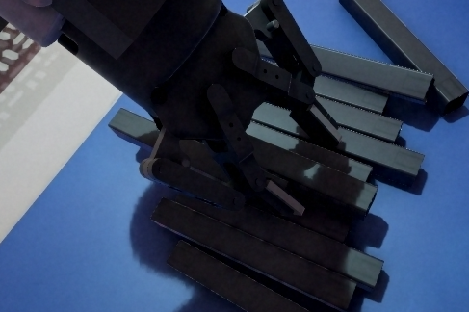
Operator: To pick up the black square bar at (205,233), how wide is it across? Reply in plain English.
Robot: roughly 2.2 centimetres
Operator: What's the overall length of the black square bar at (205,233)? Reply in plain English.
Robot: Roughly 16.7 centimetres at its longest.
